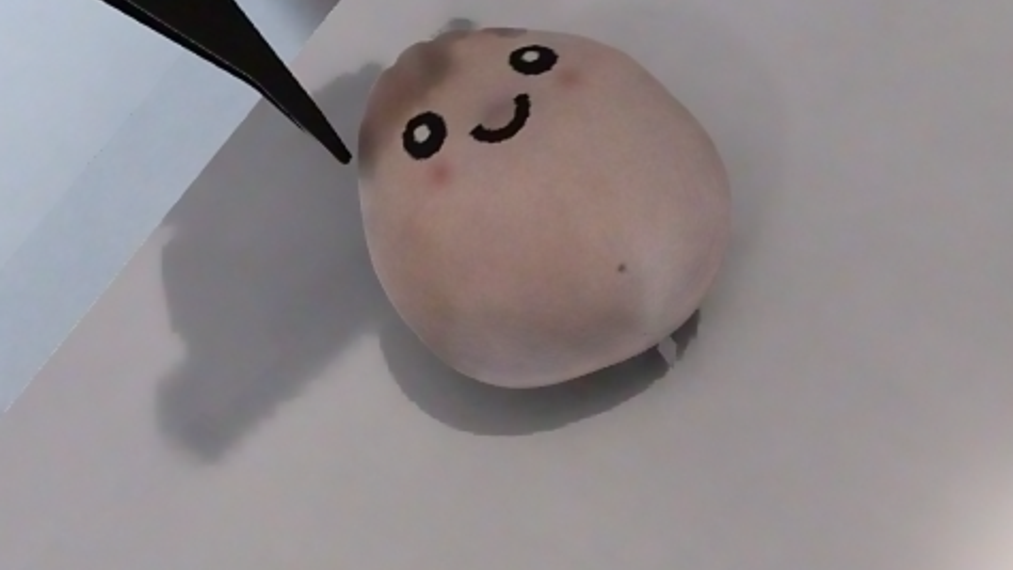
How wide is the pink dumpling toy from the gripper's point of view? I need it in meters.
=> 0.087 metres
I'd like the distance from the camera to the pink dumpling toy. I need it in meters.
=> Around 0.197 metres.
